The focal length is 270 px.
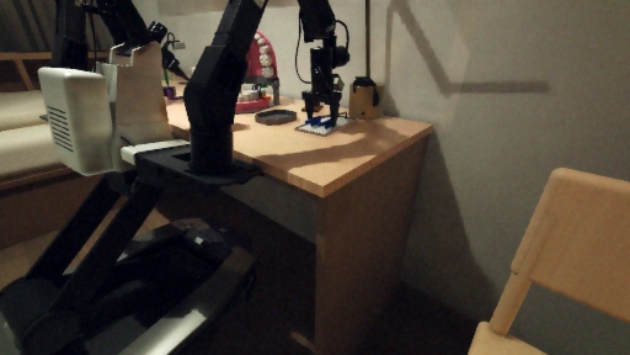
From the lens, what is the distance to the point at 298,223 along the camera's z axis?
1510 millimetres

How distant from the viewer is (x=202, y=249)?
3.344 feet

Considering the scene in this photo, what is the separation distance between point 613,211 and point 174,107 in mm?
1173

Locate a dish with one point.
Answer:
[262, 120]

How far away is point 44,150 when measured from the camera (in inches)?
55.57

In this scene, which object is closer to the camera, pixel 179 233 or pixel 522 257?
pixel 522 257

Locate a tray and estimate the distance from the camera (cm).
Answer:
(341, 121), 85.9 cm

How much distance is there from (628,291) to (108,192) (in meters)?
1.088

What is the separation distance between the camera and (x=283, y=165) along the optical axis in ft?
1.835

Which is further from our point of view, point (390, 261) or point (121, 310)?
point (390, 261)

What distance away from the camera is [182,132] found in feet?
2.591

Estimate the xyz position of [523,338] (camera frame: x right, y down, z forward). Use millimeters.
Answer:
(689, 530, 902)

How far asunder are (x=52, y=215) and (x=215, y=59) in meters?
1.710

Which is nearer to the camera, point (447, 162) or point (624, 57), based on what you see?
point (624, 57)

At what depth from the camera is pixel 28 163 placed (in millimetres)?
1381

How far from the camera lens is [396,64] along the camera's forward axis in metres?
0.875

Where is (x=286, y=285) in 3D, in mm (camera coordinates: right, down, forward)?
(-130, 482, 1224)

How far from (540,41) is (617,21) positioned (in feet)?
0.395

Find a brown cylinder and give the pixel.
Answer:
[361,102]

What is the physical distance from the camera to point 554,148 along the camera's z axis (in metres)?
0.690
